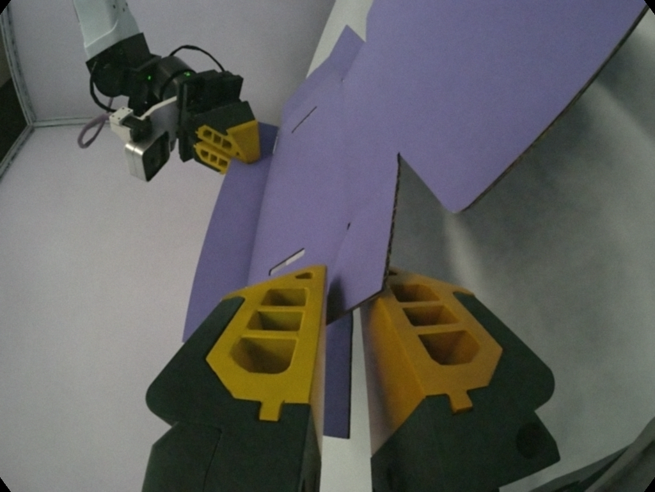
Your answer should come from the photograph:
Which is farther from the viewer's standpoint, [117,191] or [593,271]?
[117,191]

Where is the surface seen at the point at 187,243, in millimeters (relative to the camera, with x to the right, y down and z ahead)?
(-303, -5, 547)

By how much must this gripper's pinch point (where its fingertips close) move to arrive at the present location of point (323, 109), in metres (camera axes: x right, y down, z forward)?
(-0.008, -0.118, 0.103)

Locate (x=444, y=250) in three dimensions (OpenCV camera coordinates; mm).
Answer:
(67, 2, 150)

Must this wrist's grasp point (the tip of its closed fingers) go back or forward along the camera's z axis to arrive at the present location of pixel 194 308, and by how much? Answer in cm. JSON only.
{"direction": "forward", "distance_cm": 6.9}

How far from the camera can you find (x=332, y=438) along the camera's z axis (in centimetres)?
26.9

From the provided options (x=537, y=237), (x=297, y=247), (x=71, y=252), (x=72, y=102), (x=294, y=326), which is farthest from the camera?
(x=72, y=102)

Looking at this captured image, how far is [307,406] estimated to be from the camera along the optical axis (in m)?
0.033

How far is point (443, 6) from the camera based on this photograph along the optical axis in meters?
0.066

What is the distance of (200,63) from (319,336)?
780 millimetres

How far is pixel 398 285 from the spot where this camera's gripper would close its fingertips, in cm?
2.8

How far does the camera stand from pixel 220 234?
0.199 m

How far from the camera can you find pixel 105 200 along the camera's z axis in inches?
20.28

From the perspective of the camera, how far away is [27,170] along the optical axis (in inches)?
17.42

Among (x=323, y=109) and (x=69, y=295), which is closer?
(x=323, y=109)

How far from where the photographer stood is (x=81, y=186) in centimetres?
50.3

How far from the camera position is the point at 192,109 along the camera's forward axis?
0.726 feet

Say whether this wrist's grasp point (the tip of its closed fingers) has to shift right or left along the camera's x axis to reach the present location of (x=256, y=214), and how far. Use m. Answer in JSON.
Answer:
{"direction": "left", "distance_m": 0.063}

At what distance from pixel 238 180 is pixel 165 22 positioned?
2.004ft

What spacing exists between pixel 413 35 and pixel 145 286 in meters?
0.579

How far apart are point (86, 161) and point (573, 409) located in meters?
0.952

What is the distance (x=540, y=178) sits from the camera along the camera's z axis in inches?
3.59

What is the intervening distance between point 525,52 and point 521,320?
103mm

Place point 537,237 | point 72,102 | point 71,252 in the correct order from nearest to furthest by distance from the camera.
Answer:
point 537,237
point 71,252
point 72,102

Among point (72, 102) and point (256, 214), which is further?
point (72, 102)

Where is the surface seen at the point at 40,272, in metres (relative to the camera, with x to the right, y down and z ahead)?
(-0.638, 0.059, 0.373)

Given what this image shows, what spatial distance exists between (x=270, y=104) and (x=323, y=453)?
32.07 inches
